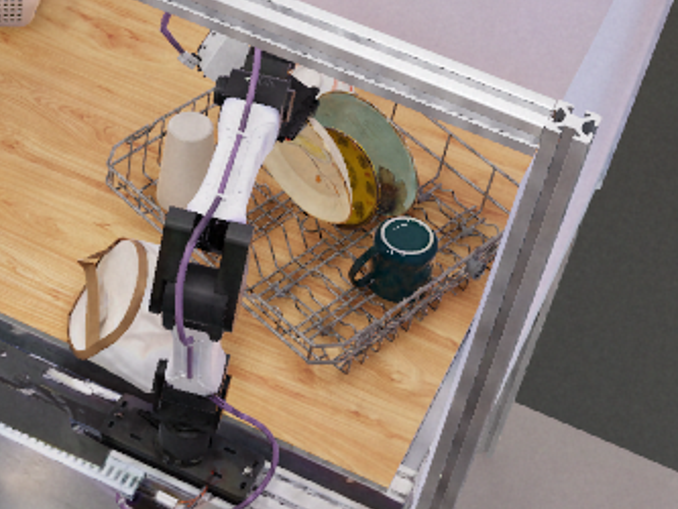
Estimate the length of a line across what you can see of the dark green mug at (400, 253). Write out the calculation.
Actual span ≈ 11.5 cm
Edge pixels: (379, 296), (417, 219)
Apparent span = √((417 − 379)² + (296 − 219)²) = 86 px
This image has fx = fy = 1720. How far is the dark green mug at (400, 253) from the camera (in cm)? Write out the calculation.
Depth = focal length × actual span / apparent span = 1720 × 11.5 / 86 = 230.0 cm
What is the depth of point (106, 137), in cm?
248.2
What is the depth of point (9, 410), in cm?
214.2
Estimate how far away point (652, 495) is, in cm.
307.1
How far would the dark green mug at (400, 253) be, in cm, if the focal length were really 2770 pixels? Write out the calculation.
Depth = focal length × actual span / apparent span = 2770 × 11.5 / 86 = 370.4 cm
